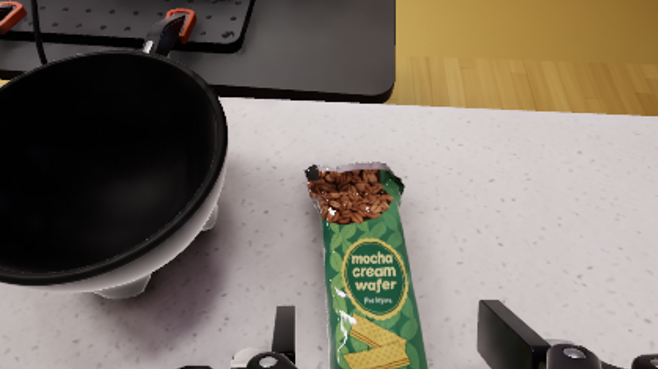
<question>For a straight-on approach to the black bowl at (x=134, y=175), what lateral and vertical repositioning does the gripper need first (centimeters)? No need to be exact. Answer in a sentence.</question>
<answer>To line the gripper up with the black bowl, it should move 12 centimeters left and 5 centimeters up.</answer>
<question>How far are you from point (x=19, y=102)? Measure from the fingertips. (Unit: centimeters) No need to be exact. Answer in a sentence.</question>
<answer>From the fingertips, the distance to point (x=19, y=102) comes to 19 centimeters.</answer>
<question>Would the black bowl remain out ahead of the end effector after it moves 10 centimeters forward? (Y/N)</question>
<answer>N</answer>
